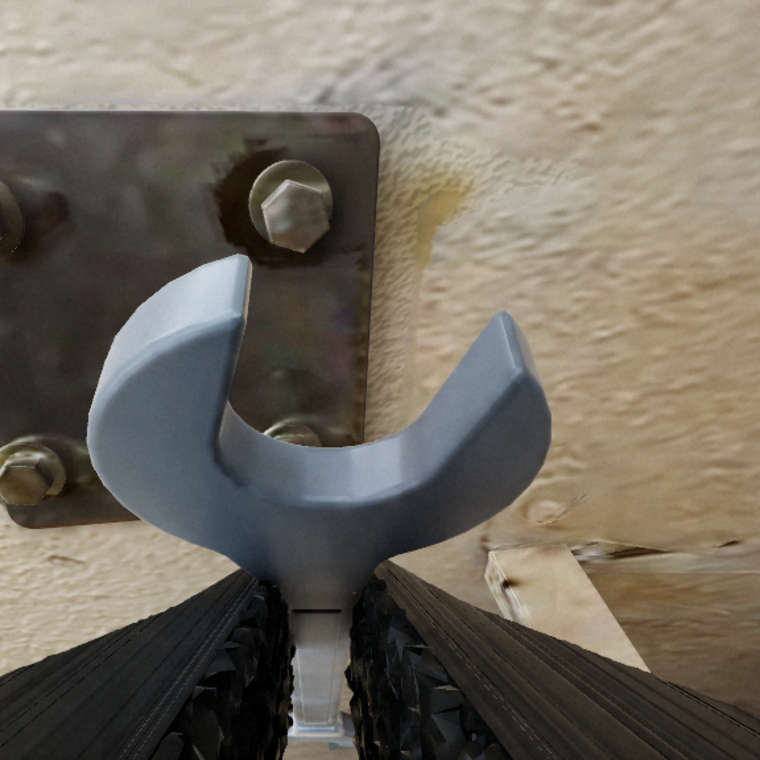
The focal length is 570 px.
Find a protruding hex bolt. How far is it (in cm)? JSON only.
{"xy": [275, 202], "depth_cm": 11.9}
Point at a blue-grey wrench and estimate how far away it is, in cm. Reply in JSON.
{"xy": [367, 503], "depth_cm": 4.7}
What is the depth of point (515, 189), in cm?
15.2
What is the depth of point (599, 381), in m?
0.184
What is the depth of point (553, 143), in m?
0.147
